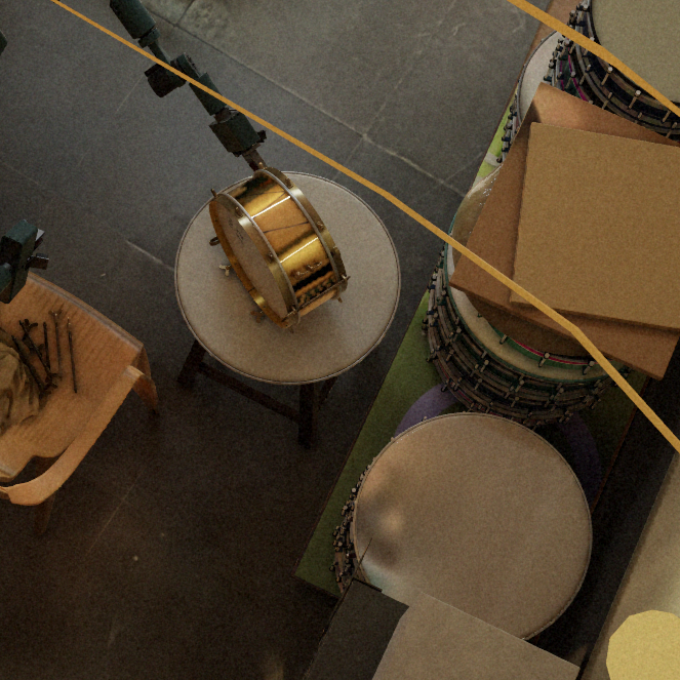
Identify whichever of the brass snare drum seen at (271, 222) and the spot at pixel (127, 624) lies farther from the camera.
spot at pixel (127, 624)
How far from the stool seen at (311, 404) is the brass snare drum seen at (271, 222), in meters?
0.60
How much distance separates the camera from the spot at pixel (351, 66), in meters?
4.45
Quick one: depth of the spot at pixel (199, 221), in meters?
3.76
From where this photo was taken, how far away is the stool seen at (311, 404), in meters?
3.89
